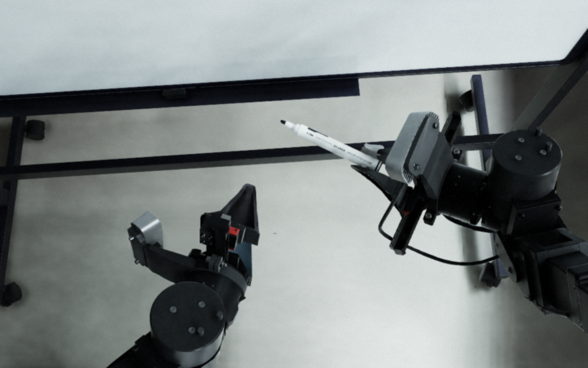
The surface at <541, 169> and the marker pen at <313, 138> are 0.26 m apart.
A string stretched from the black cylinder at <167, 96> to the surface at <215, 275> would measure 0.44 m.
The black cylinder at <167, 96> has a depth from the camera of 0.92 m.
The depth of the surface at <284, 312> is 1.45 m.
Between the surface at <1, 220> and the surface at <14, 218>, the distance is 0.10 m.
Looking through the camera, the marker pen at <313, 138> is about 0.68 m away.
